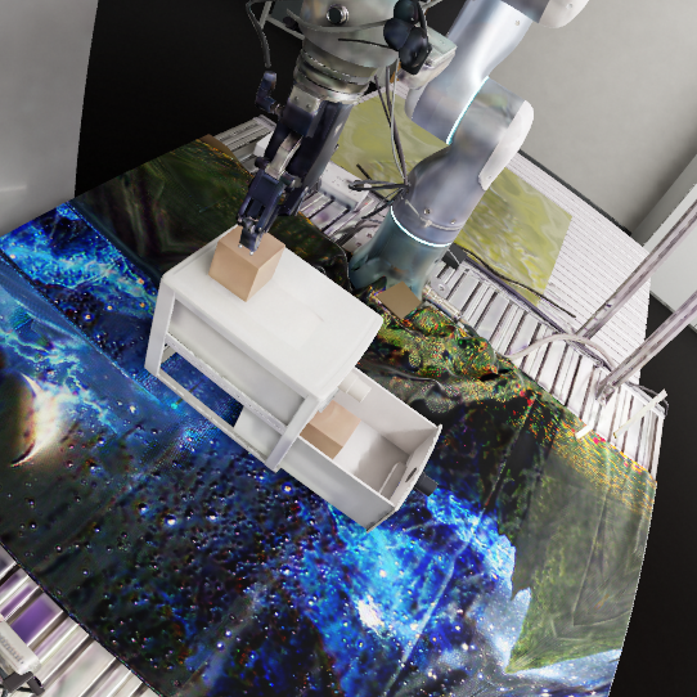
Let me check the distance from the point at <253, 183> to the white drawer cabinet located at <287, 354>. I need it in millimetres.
About 211 mm
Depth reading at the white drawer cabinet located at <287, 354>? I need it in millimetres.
About 646 mm
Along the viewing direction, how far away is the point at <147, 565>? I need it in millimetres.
About 627 mm
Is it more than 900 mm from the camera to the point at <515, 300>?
Yep
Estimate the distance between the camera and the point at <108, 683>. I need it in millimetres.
About 526 mm
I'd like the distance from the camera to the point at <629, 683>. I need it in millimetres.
About 1557 mm
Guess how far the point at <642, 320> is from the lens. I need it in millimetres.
About 1618 mm
